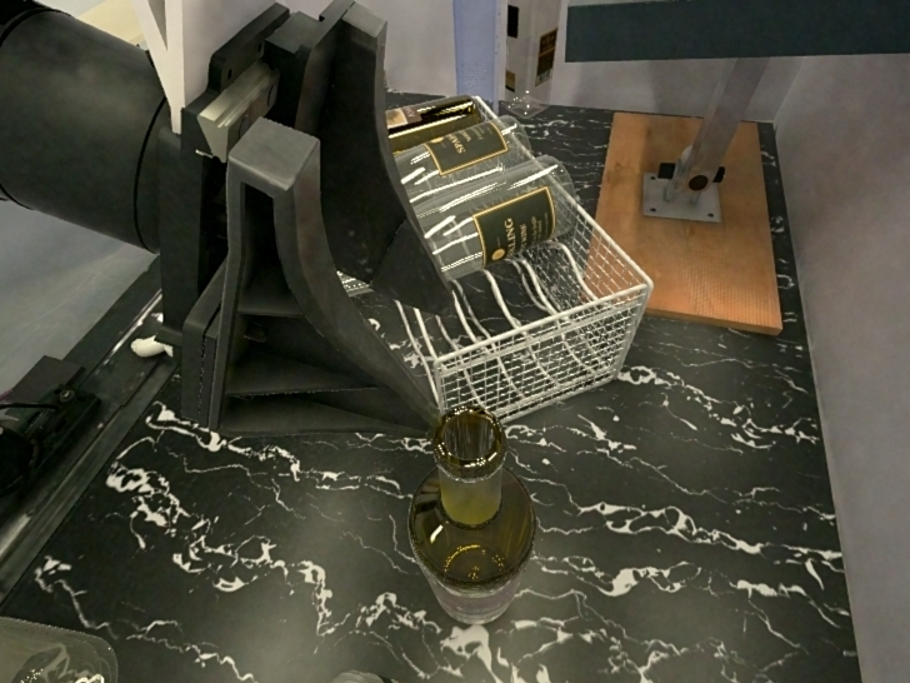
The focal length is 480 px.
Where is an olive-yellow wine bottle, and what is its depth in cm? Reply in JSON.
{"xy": [465, 569], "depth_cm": 24.1}
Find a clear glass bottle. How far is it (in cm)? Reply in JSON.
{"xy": [529, 199], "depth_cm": 43.9}
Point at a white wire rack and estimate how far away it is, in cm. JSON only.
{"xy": [639, 308], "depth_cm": 42.7}
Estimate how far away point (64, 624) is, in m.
0.426
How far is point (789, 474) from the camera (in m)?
0.455
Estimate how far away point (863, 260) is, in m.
0.467
